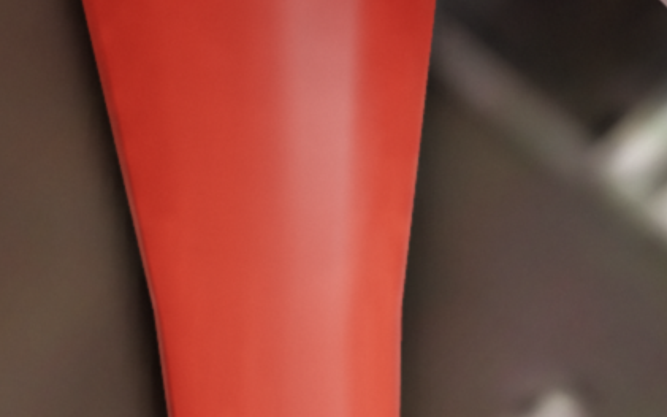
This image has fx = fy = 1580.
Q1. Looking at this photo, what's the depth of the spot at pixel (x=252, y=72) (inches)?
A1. 3.3

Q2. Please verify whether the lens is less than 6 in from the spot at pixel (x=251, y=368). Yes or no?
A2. Yes.

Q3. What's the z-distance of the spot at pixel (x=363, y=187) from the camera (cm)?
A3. 8.8

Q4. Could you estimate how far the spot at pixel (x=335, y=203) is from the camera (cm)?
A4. 8.7

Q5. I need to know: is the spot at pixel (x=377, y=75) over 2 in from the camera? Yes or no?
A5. Yes.

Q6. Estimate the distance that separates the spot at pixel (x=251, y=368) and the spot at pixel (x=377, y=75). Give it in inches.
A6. 0.8

